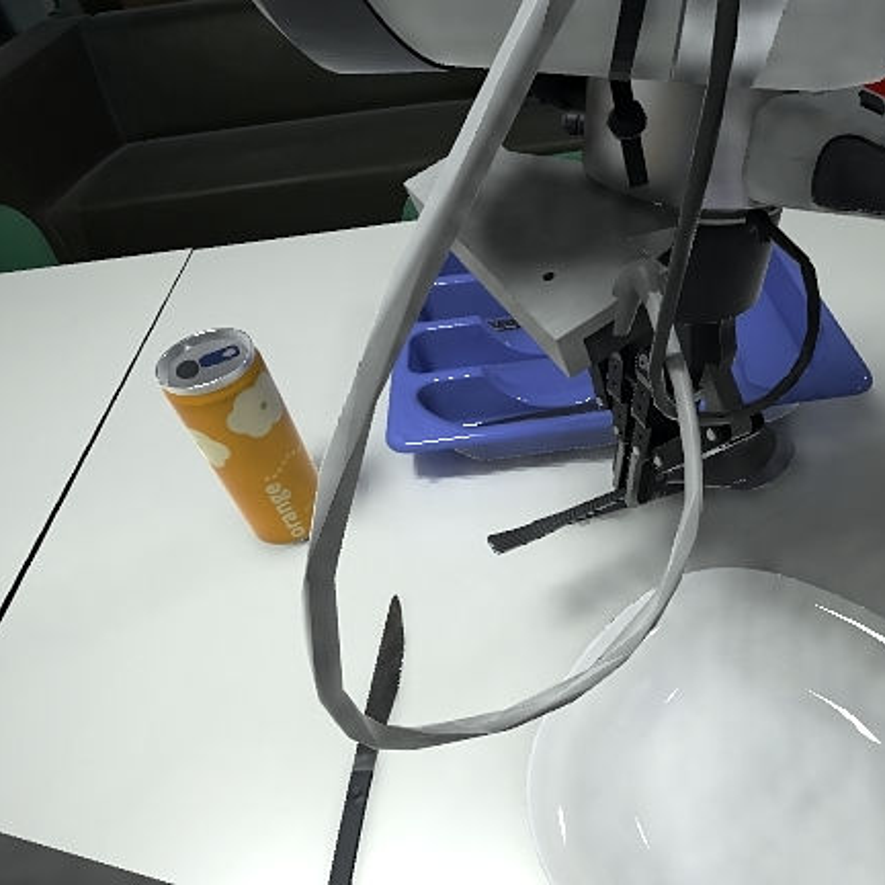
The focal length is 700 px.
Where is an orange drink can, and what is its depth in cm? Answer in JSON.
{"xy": [228, 400], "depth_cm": 39.4}
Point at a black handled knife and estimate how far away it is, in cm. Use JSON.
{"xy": [349, 822], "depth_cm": 35.3}
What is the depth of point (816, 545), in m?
0.445
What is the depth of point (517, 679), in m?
0.402
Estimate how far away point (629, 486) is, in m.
0.374
